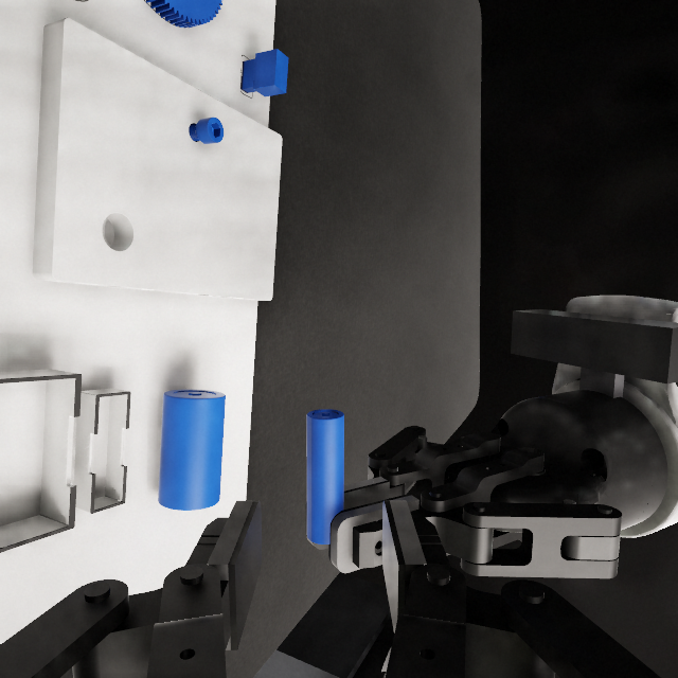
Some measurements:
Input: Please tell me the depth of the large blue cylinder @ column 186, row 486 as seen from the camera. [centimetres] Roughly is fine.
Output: 28 centimetres
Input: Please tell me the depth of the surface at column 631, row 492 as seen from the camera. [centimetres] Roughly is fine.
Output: 25 centimetres
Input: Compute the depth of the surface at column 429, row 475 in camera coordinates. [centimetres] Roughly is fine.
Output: 25 centimetres
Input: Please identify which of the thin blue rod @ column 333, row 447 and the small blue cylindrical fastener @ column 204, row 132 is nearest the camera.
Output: the thin blue rod
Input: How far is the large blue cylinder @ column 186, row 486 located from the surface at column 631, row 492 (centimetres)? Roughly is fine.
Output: 22 centimetres
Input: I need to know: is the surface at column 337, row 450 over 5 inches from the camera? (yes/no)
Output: yes
